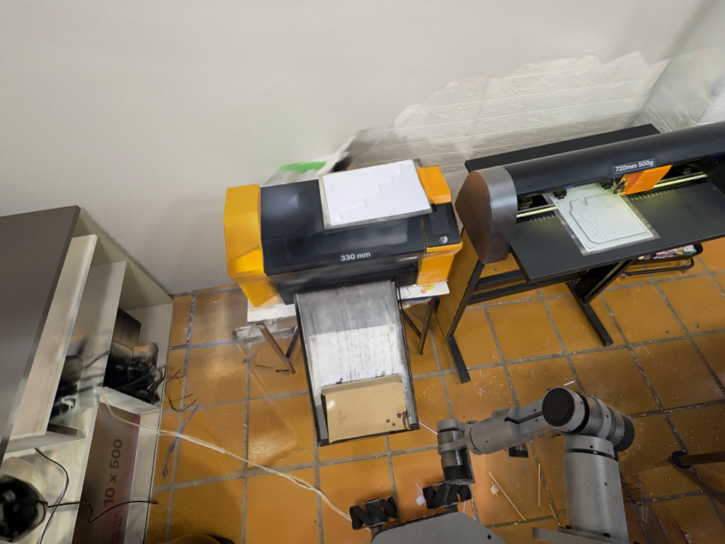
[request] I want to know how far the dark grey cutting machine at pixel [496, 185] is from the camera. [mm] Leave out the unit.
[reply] 995
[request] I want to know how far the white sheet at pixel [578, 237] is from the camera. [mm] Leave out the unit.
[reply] 1079
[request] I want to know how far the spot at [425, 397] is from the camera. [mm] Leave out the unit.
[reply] 1750
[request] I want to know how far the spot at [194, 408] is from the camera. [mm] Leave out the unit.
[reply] 1768
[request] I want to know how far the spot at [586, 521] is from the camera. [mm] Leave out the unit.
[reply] 562
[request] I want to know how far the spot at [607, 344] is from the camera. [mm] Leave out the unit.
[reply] 1816
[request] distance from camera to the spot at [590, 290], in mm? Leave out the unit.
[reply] 1889
